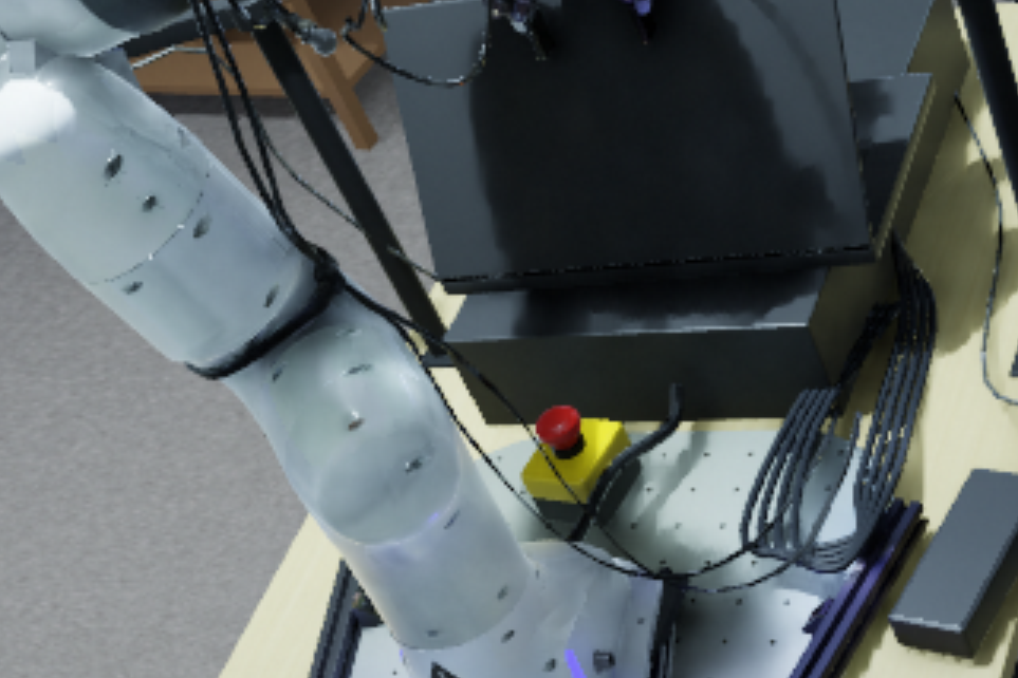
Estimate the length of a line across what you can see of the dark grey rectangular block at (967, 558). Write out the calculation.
Real span ≈ 7.0 cm
Endpoints: (932, 539), (1014, 584)
Span in the image = √((1014 − 932)² + (584 − 539)²) = 94 px
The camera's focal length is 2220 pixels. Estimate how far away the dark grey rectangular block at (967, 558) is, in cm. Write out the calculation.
Depth = focal length × real span / span in the image = 2220 × 7.0 / 94 = 165.3 cm
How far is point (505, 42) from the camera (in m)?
1.841
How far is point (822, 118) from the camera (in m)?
1.759
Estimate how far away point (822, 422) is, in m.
1.797
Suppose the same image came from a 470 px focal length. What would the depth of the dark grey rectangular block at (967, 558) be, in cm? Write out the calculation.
Depth = focal length × real span / span in the image = 470 × 7.0 / 94 = 35.0 cm
